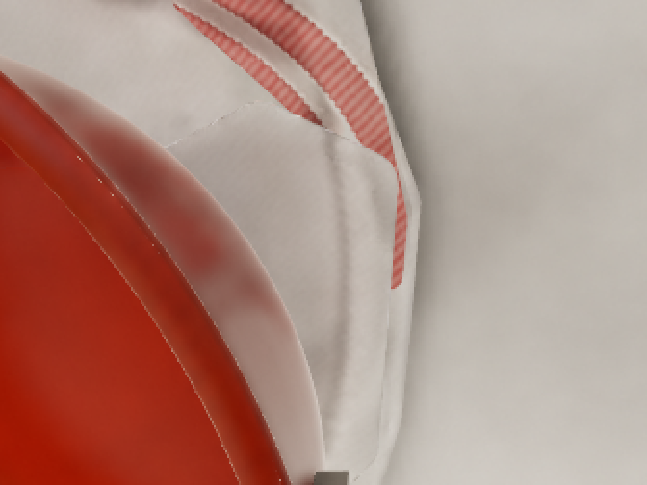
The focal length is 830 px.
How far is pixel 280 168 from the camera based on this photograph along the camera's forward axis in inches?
7.13

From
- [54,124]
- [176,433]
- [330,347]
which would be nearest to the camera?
[54,124]

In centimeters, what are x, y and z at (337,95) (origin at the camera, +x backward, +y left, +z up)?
(-17.2, -0.3, 3.0)

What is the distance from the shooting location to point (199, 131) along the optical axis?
18.6 cm

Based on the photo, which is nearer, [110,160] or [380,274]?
[110,160]

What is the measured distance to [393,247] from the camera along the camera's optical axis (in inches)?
6.95

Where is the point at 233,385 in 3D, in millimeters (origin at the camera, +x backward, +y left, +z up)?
(-85, 9, -15)

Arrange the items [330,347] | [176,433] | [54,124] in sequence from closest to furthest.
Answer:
[54,124] → [176,433] → [330,347]

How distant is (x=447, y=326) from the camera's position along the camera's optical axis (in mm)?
187

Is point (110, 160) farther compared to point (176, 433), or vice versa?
point (176, 433)

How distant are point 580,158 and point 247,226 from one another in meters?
0.073

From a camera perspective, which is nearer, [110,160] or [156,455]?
[110,160]

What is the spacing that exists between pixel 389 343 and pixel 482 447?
0.114 ft

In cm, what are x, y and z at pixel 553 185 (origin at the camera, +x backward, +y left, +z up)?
(-16.9, -4.7, 1.1)

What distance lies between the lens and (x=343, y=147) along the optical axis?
17.4cm

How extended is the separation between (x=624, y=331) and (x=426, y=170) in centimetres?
5.4

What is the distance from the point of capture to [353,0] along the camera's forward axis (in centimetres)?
16.6

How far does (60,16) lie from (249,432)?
13.8cm

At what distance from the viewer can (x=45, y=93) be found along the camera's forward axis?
0.107m

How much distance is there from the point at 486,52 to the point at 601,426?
0.084 m

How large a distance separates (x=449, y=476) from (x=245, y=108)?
99 mm

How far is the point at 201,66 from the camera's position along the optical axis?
0.184 metres

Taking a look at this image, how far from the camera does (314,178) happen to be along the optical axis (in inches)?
7.03
